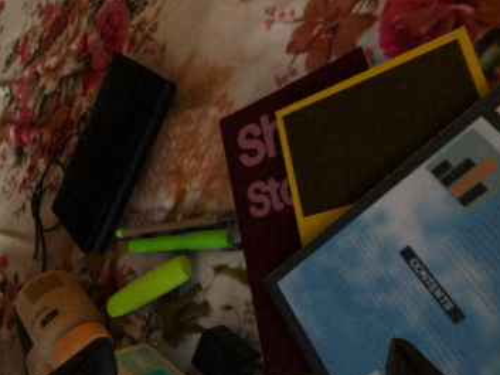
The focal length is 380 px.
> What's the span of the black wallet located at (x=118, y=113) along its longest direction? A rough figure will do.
about 19 centimeters
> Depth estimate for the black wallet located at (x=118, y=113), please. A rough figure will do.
about 37 centimeters
